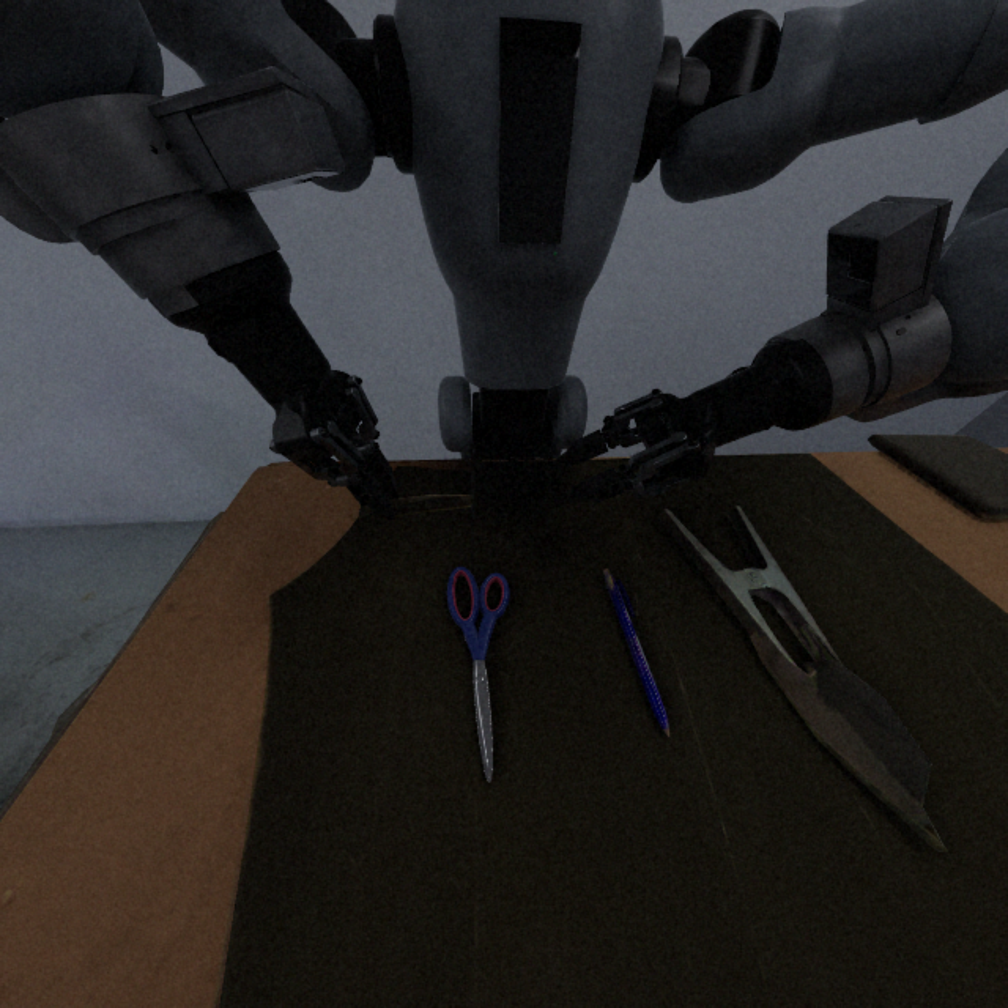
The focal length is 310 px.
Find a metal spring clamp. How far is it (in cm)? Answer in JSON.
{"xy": [824, 700], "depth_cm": 26.0}
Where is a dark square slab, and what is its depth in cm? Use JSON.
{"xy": [948, 459], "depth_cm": 49.8}
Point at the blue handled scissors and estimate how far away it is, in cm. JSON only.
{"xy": [484, 722], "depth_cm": 25.0}
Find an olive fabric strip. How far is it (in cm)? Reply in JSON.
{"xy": [410, 509], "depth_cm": 30.3}
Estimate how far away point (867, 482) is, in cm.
48.4
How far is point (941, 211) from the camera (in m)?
0.150
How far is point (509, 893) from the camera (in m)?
0.196
